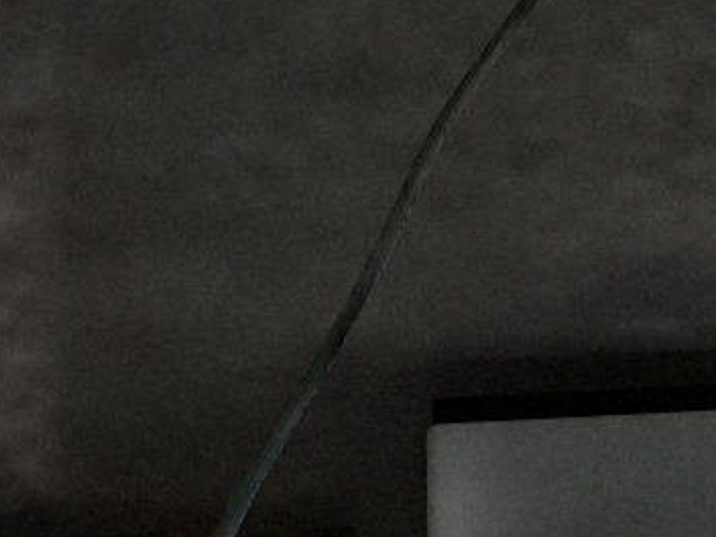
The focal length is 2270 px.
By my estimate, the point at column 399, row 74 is 1.74 metres from the camera.
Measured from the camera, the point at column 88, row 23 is 1.71 metres away.
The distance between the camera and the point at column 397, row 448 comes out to 1.98 metres.
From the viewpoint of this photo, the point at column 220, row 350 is 1.91 metres away.
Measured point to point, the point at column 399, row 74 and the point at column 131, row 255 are 0.28 metres apart.
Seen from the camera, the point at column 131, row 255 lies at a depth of 1.85 metres.
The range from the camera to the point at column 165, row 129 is 1.77 metres.
